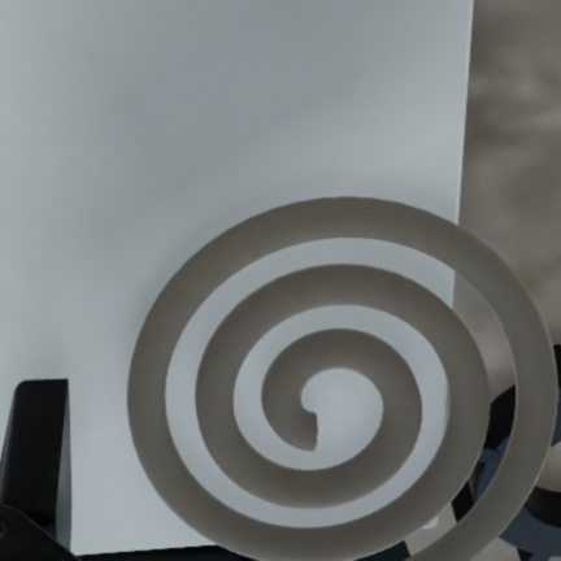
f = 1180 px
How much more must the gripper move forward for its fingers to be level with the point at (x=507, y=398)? 31 mm
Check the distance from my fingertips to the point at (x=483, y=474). 51 mm
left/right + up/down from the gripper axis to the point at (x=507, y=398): 36 mm to the right, then 13 mm down
